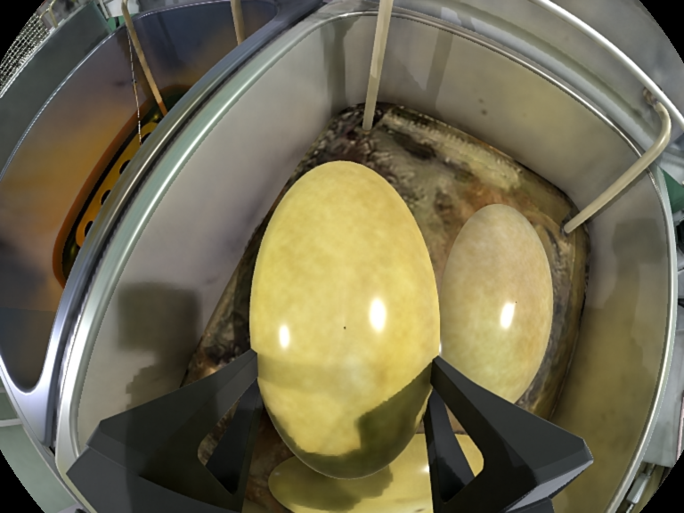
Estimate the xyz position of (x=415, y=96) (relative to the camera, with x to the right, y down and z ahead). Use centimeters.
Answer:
(5.4, -11.7, 16.9)

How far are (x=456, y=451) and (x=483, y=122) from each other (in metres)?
0.196

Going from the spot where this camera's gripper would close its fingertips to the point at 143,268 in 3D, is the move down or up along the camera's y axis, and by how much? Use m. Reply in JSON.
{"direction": "up", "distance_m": 0.039}

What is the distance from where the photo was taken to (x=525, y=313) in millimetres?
127

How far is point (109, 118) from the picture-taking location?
0.703 feet

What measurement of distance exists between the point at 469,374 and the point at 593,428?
9.3cm

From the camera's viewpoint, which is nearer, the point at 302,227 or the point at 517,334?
the point at 302,227

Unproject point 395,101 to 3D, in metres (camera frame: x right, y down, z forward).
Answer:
(0.041, -0.118, 0.180)

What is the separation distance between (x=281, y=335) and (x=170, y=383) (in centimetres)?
9.6

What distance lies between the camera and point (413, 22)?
117mm

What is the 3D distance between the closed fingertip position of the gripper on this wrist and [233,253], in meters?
0.084

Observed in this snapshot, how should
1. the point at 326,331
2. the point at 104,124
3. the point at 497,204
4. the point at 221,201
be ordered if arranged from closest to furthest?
the point at 326,331 < the point at 221,201 < the point at 497,204 < the point at 104,124

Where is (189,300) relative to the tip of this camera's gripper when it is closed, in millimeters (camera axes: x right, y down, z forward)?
(-78, -21, 12)

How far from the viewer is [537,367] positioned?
0.419 ft

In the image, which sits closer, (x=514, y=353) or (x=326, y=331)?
(x=326, y=331)

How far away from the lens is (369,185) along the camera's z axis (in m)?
0.104

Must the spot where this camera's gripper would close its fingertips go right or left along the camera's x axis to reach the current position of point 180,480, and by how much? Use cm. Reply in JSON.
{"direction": "left", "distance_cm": 3.8}

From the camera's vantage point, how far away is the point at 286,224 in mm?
100

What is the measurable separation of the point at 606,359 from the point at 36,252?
0.525 meters

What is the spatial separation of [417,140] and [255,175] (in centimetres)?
11.3

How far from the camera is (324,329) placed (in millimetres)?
85

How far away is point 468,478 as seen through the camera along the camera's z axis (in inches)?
2.61

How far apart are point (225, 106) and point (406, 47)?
0.407 ft

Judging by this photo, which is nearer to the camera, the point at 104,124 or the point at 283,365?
the point at 283,365

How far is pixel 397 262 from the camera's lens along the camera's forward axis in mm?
93

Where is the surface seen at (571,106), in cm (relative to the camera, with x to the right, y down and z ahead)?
(14.4, -9.4, 10.7)

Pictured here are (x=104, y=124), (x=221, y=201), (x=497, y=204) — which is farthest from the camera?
(x=104, y=124)
